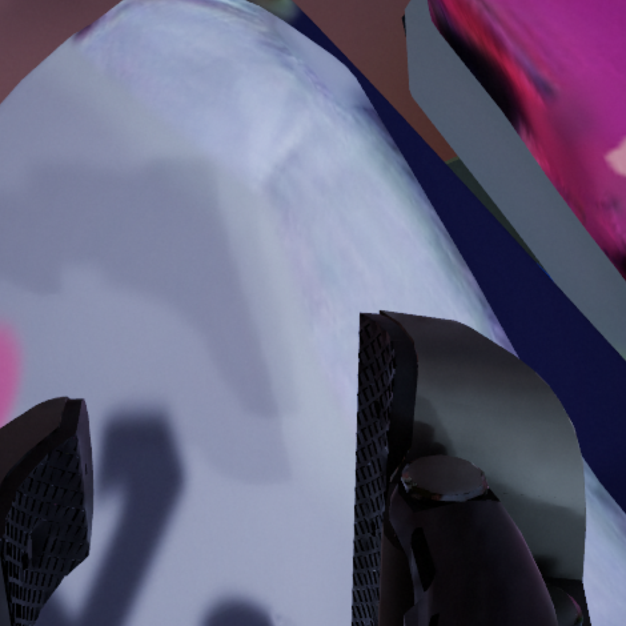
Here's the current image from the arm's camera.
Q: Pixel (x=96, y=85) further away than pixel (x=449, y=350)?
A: Yes
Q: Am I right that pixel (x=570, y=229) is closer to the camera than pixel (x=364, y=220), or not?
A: No
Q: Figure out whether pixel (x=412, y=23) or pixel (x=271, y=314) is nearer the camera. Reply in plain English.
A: Pixel (x=271, y=314) is closer to the camera.
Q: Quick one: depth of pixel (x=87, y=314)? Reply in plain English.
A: Roughly 179 mm from the viewpoint.
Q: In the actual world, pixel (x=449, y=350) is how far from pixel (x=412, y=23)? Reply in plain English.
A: Around 242 mm.
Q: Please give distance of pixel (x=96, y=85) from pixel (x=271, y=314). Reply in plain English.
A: 83 mm or so.
